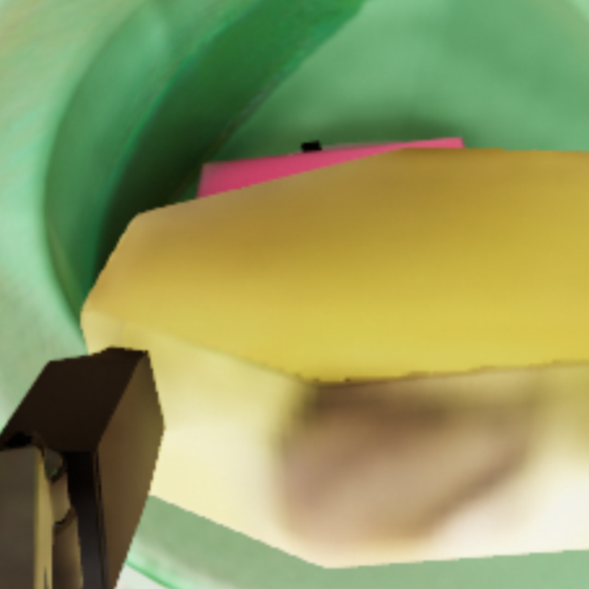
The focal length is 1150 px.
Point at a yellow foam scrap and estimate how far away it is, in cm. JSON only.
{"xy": [278, 341], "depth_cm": 15.4}
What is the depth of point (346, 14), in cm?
35.1
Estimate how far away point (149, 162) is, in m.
0.36
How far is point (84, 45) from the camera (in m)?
0.28
